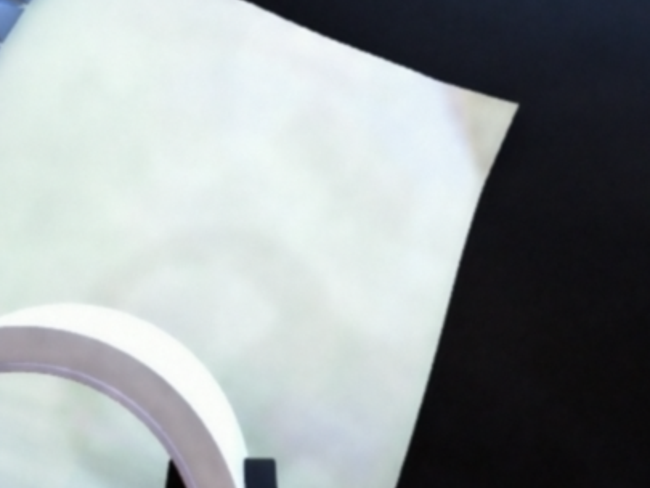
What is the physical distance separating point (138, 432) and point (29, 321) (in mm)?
97

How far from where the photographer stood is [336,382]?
0.597ft

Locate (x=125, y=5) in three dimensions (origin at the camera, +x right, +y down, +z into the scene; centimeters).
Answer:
(-8.2, -9.8, 16.1)

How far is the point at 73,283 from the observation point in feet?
0.535

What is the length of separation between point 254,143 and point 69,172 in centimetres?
7.4

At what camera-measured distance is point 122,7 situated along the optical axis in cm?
16.1

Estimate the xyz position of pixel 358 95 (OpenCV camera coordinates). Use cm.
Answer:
(1.1, -6.2, 18.3)

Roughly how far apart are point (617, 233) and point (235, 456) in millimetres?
165

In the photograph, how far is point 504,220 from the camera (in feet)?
0.625

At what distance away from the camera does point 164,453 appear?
6.77 inches

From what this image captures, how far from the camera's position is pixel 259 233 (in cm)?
17.8

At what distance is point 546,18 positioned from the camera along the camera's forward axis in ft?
0.636

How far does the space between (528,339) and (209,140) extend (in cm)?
14.1

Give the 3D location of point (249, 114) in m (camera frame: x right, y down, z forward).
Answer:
(-0.032, -0.053, 0.174)

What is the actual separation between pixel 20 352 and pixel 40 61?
0.129 meters

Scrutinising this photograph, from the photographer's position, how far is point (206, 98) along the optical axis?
0.559 feet

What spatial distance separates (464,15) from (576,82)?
0.052 m

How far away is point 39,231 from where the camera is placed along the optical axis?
6.30 inches
